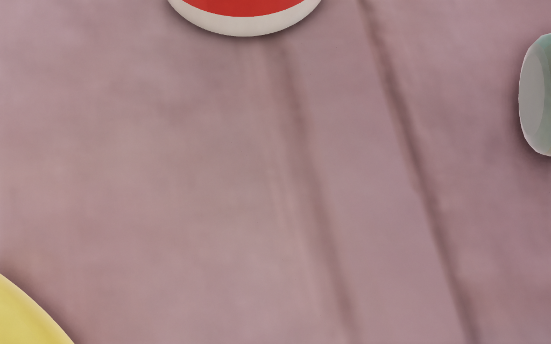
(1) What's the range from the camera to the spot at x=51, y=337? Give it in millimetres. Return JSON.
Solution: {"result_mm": 148}
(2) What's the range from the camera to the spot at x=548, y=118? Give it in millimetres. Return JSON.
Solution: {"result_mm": 179}
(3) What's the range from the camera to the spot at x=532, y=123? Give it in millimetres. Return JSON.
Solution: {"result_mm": 189}
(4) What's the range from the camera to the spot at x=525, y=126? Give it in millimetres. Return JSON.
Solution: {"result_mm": 194}
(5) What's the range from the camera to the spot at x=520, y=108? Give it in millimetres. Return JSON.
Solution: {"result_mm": 199}
